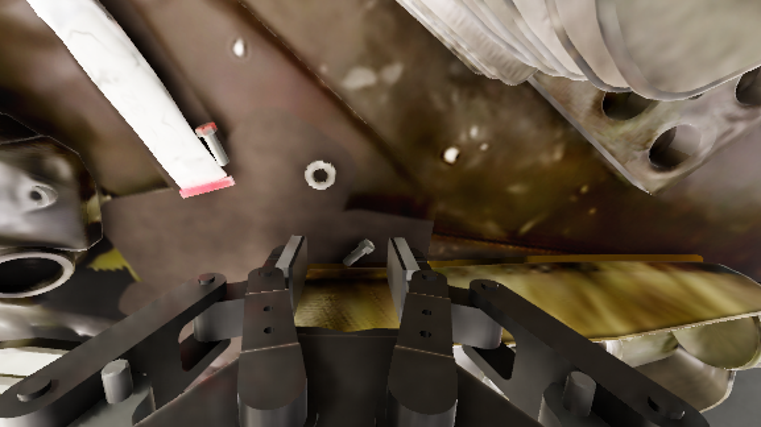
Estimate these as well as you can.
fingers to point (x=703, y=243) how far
around 20.0 centimetres
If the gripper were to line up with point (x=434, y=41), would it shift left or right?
right
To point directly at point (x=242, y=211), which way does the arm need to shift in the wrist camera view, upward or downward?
up
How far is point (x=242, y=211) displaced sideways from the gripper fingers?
left 5.6 centimetres
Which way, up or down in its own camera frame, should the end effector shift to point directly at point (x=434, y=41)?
up
